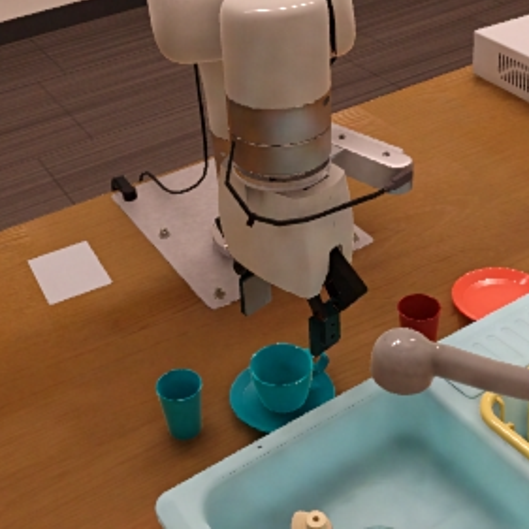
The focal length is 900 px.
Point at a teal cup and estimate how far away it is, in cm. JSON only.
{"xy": [185, 401], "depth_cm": 79.8}
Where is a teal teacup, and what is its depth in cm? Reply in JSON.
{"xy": [275, 371], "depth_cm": 86.6}
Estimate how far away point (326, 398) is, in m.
0.844
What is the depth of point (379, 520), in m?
0.682
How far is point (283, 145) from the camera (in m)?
0.651
